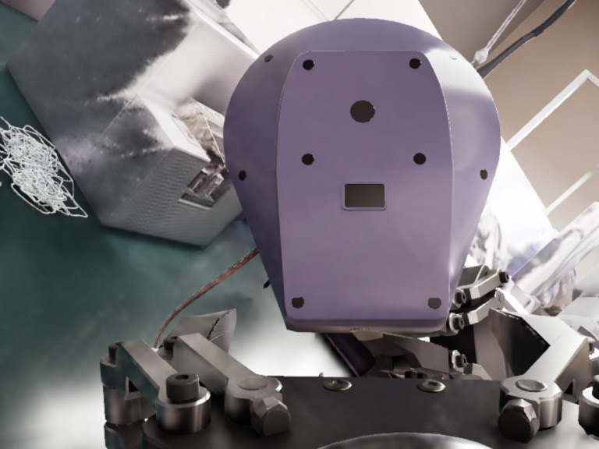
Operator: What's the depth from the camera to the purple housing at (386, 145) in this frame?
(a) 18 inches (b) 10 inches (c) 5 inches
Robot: (b)
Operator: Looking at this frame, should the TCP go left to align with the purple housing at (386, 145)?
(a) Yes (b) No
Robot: (b)
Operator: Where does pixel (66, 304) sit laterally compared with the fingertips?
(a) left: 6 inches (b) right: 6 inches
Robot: (a)
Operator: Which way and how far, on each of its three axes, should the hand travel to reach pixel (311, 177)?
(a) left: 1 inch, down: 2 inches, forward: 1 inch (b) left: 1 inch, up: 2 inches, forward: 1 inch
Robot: (b)
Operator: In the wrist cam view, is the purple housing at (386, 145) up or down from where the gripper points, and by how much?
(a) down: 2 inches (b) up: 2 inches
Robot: (b)
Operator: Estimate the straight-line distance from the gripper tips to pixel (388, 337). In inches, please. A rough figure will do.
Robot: 1 inch
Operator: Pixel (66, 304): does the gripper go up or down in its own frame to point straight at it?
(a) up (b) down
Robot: (b)
